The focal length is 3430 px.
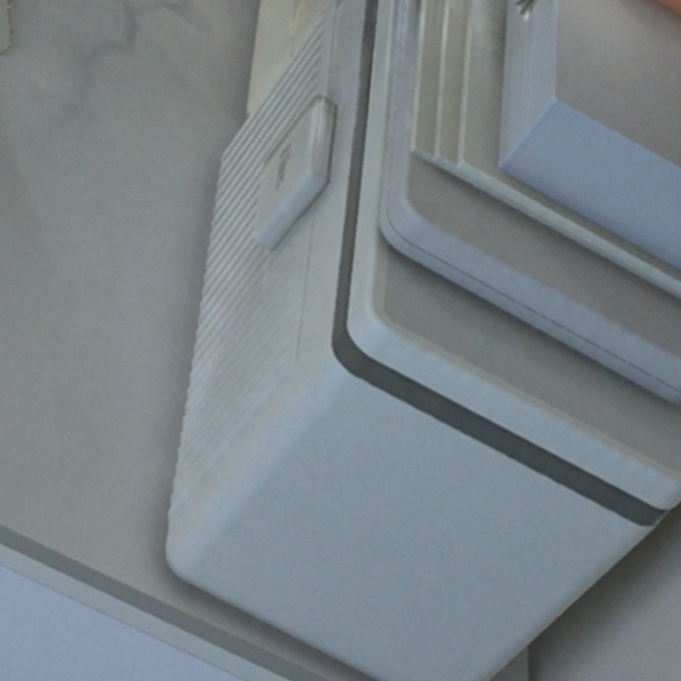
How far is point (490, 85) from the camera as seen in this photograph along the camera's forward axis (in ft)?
4.89

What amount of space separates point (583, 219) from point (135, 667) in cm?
27.8

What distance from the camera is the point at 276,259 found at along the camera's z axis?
1.53 metres

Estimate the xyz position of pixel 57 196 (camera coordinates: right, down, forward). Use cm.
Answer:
(-13.5, -6.8, 162.9)

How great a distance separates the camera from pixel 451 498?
1435 mm

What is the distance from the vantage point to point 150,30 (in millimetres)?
1771

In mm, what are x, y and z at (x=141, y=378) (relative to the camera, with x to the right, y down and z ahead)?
(-92, 18, 1571)

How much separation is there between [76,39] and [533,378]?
414 mm

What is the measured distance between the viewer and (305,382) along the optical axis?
1.41 m

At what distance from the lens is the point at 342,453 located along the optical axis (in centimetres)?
142.3

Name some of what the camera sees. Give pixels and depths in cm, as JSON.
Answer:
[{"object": "white flat box", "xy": [509, 274], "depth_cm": 142.1}, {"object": "thin rectangular slab", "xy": [482, 96], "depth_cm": 148.1}, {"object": "white storage box", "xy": [440, 553], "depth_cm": 145.6}]

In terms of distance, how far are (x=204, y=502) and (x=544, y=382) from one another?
0.519 feet

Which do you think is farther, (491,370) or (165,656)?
(165,656)

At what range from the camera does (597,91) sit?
4.749 feet

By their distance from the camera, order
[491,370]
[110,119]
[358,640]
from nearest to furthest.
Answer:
[491,370]
[358,640]
[110,119]

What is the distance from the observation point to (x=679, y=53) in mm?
1509

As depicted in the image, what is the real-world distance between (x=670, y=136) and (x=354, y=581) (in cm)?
23.3

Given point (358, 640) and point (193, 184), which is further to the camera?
point (193, 184)
